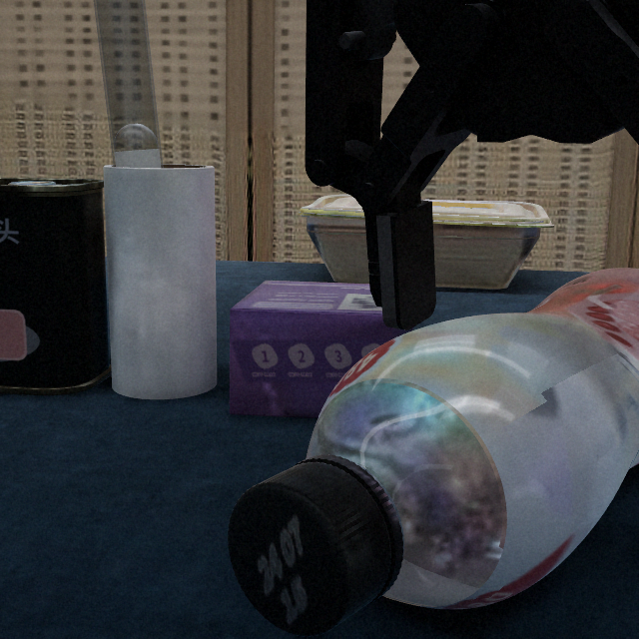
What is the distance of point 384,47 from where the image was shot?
24.6 centimetres

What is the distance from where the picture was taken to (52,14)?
1.07 metres

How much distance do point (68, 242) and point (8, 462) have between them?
0.10 meters

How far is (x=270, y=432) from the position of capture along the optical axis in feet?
1.05

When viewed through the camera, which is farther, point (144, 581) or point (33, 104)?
point (33, 104)

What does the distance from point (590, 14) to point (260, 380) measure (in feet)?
0.62

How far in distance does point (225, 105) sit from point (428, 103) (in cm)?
93.0

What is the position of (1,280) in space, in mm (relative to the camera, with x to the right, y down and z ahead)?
(-133, -17, 352)

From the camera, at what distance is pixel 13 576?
21.4cm

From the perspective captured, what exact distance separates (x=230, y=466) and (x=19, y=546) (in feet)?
0.25

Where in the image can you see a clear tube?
(132, 66)

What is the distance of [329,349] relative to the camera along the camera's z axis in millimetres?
326

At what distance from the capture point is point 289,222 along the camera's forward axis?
3.710 feet

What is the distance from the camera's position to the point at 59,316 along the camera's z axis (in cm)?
35.5

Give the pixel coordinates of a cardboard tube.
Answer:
(141,225)

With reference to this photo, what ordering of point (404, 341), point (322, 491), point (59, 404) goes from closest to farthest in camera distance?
1. point (322, 491)
2. point (404, 341)
3. point (59, 404)

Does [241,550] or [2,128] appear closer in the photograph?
[241,550]

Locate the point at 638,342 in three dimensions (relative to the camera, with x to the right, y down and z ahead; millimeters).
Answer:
(94, 7, 249)

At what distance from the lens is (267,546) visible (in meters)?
0.16
